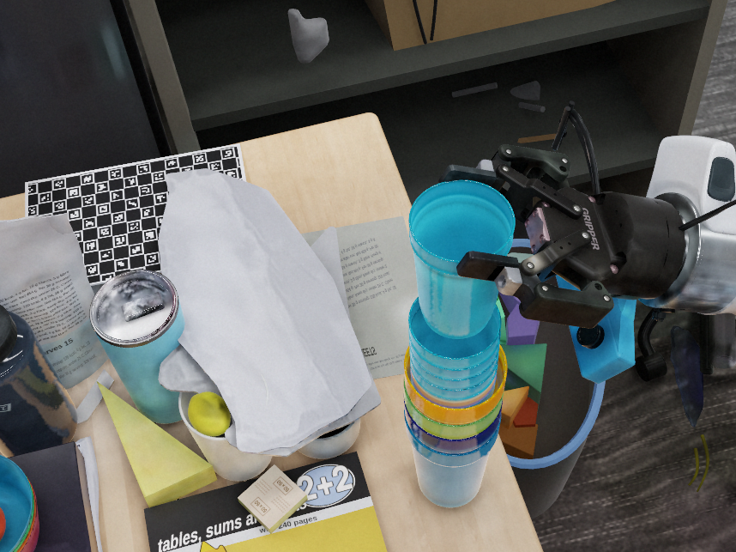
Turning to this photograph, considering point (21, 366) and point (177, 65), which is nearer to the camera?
point (21, 366)

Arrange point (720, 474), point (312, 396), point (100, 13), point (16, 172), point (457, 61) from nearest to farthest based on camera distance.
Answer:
point (312, 396)
point (100, 13)
point (16, 172)
point (457, 61)
point (720, 474)

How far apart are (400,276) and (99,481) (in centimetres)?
40.8

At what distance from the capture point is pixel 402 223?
1.292 m

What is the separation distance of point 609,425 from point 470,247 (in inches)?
60.45

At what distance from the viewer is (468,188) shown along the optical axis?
0.768 metres

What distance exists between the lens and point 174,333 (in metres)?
1.031

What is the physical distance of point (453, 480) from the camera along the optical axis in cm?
101.4

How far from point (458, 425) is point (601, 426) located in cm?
141.6

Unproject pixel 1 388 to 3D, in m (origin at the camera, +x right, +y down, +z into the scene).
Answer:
(-0.347, 0.107, 0.993)

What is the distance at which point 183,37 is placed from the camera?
185.0 cm

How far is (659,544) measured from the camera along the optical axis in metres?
2.101

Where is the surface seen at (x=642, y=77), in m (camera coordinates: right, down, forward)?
(0.554, -0.402, 2.175)

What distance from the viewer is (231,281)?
111.4 cm

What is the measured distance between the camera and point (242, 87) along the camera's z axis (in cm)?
176.7

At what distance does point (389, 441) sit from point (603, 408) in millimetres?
1247

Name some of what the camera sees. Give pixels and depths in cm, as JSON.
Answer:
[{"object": "white crumpled sheet", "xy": [233, 250], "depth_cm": 114.0}, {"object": "light blue cup", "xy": [447, 215], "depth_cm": 78.9}, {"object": "yellow wedge", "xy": [175, 476], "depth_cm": 107.6}]

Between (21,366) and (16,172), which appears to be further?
(16,172)
